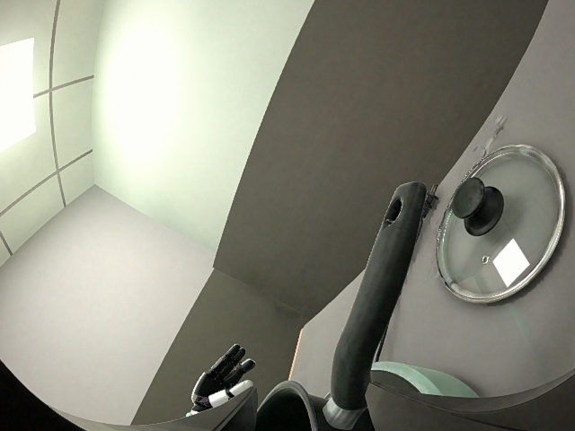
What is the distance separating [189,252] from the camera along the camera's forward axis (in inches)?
67.38

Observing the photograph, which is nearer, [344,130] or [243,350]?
[243,350]

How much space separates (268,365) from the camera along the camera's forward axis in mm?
1049

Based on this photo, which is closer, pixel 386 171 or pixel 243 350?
pixel 243 350

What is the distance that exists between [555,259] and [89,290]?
1.823m

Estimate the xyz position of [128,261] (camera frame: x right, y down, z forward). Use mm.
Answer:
(-1056, 306, 1441)

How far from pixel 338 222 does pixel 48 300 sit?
1675 millimetres

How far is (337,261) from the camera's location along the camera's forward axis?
3.346 ft

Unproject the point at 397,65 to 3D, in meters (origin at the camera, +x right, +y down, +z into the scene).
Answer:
(0.302, -0.410, 0.570)

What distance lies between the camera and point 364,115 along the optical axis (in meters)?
0.676

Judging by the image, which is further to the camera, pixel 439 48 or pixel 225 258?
pixel 225 258

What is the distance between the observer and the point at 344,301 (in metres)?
0.546

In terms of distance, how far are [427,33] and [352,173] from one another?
0.496m

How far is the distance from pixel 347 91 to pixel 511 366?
0.708m

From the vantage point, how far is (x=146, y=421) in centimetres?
64.8

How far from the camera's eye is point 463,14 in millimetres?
421

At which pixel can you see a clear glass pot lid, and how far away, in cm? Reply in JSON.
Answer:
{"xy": [497, 197], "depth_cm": 20.2}

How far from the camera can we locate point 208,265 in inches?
67.22
